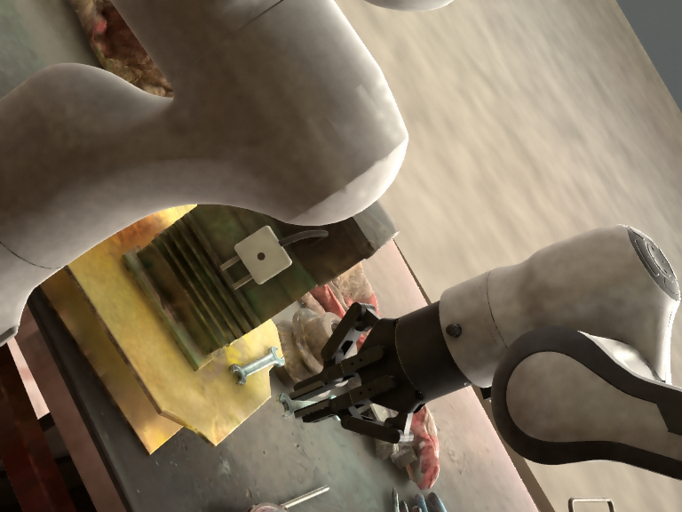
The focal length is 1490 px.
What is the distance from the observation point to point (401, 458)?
1587mm

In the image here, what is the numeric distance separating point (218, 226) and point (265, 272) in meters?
0.061

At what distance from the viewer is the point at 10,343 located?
9.348ft

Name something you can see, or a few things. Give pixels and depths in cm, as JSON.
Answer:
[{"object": "spanner", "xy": [289, 403], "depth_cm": 130.0}]

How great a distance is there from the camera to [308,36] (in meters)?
0.854

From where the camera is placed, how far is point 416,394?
1.249 m

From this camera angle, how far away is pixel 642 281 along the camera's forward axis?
113.2 centimetres

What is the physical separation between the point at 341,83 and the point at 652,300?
390 millimetres

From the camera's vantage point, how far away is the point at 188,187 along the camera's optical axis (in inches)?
35.08

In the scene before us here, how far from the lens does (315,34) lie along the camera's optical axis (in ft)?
2.810

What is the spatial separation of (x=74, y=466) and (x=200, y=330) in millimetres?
243

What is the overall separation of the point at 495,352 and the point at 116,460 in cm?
31.2

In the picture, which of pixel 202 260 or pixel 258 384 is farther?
pixel 258 384

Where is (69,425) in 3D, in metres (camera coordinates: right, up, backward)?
(-0.216, -0.135, -1.192)

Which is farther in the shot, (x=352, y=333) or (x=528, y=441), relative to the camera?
(x=352, y=333)

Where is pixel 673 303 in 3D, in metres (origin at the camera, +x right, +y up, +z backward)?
(0.256, -0.037, -1.149)

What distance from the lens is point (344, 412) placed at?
4.214 feet

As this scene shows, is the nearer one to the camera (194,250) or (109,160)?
(109,160)
